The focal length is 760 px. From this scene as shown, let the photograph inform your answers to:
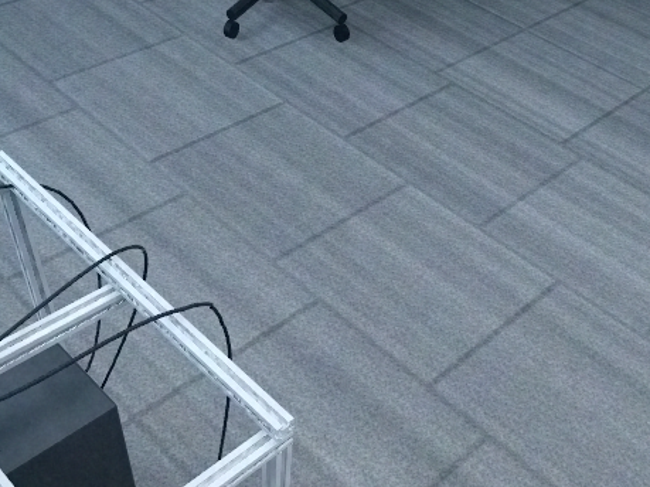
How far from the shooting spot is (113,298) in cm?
77.6

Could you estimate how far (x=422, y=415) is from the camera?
1531mm

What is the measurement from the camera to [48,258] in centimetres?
179.8

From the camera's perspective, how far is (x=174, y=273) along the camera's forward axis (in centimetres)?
178.8

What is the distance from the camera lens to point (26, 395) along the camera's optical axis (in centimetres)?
94.4

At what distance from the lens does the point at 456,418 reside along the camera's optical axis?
5.022ft

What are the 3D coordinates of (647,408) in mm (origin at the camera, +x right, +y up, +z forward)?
(693, -355, 1582)

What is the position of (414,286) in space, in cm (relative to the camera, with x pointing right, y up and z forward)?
(21.4, -10.7, 181.1)

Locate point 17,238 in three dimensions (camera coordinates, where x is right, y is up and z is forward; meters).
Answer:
(-0.380, 0.003, 0.962)

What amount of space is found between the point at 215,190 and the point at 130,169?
0.785ft

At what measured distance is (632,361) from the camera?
1.679 m

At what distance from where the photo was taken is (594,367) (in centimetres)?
165.9

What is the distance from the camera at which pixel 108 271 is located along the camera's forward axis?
77.5cm
